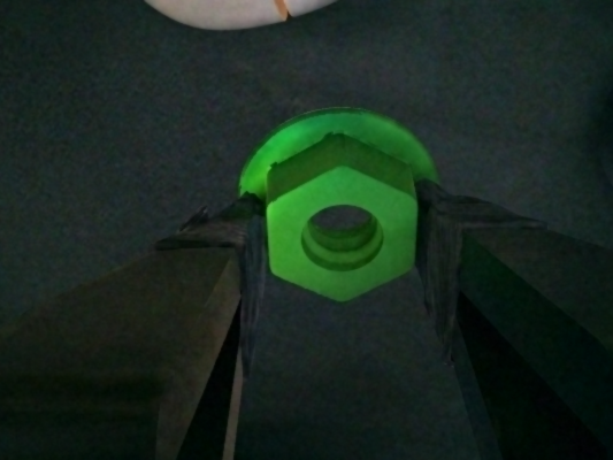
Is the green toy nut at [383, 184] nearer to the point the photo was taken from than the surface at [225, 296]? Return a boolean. false
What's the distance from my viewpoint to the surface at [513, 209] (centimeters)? 21.9
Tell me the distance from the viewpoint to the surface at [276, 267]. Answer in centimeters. 14.4
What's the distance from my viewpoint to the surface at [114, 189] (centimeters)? 21.2
